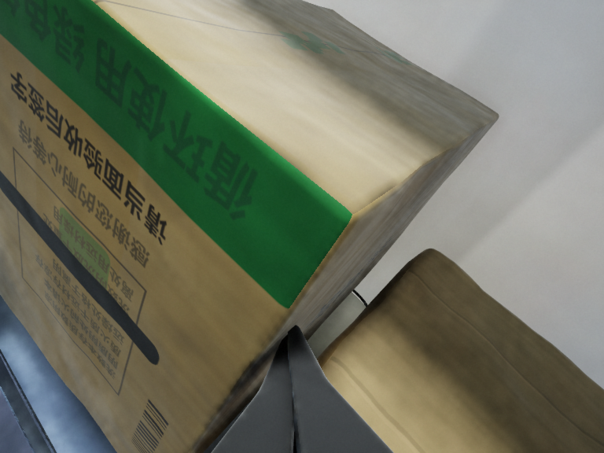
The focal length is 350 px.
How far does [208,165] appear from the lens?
69 mm

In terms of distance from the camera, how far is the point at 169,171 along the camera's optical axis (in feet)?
0.249

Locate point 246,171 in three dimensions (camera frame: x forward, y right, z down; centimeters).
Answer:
(6.4, -1.0, -1.0)

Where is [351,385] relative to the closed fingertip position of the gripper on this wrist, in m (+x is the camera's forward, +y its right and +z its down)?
(0.032, 0.023, 0.028)

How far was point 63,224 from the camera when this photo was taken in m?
0.114

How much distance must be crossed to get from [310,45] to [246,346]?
0.112 metres

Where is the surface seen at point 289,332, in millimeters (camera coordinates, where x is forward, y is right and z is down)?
(101, -4, 30)

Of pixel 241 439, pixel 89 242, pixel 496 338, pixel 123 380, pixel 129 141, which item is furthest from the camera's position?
pixel 496 338

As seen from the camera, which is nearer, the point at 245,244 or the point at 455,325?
the point at 245,244

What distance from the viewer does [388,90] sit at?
136mm

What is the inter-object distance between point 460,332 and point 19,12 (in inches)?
8.68

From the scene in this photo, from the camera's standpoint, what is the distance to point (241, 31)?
107 mm

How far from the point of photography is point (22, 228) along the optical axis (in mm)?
136

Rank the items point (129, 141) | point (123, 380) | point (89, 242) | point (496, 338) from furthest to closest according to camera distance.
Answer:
point (496, 338) → point (123, 380) → point (89, 242) → point (129, 141)

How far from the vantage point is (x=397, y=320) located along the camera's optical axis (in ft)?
0.594

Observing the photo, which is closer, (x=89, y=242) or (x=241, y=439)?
(x=241, y=439)

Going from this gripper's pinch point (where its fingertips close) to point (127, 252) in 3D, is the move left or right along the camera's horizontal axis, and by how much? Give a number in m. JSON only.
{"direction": "left", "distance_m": 0.045}

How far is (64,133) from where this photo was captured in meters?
0.096

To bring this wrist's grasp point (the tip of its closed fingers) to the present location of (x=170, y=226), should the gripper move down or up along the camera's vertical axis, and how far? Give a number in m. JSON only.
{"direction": "up", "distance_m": 0.037}

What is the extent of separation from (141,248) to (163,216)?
1.7cm

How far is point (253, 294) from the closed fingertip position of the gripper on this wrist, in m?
0.046

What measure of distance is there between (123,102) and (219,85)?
0.079 feet

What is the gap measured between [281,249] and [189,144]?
0.093 ft

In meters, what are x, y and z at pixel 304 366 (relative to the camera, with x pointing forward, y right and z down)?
(0.081, 0.001, 0.032)

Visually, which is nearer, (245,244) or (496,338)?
(245,244)

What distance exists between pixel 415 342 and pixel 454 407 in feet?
0.103

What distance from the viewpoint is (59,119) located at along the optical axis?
95mm
